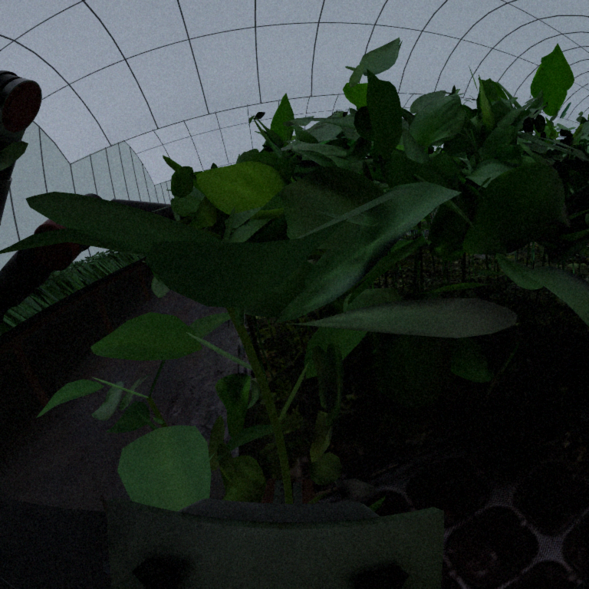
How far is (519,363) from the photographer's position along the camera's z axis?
18.2 cm

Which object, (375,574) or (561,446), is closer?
(375,574)

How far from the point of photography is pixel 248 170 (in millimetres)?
109

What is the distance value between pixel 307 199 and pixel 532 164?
0.078 meters

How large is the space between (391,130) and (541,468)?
0.183m

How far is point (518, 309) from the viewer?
0.254m

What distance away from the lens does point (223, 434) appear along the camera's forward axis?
0.104 m

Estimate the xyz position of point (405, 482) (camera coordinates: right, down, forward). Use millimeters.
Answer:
(61, 103, 130)

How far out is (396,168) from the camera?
89 mm

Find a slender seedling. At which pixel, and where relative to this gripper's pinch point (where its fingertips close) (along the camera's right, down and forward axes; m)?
(144, 474), offset (-0.028, -0.044, -0.049)

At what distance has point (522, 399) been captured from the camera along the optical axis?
147 mm

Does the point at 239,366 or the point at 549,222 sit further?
the point at 239,366

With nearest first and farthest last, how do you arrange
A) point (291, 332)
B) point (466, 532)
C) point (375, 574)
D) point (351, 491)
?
point (375, 574), point (351, 491), point (466, 532), point (291, 332)

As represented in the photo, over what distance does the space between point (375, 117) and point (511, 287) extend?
338 millimetres

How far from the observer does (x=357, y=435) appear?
6.72 inches

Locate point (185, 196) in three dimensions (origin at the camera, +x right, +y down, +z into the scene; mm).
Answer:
(-63, -57, 157)

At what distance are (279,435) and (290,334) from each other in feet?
0.914

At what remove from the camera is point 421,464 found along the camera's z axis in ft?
0.451
